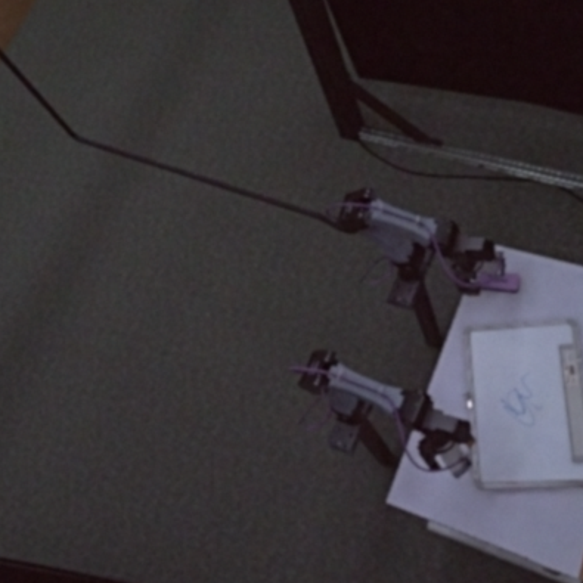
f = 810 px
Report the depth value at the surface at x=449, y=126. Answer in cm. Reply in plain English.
Around 328 cm.
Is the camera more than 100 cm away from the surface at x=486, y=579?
yes
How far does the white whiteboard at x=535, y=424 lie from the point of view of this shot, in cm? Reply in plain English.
Its depth is about 213 cm.
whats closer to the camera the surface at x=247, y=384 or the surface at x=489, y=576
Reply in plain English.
The surface at x=489, y=576 is the nearer one.
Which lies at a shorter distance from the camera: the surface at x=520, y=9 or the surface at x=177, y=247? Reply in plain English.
The surface at x=520, y=9 is in front.
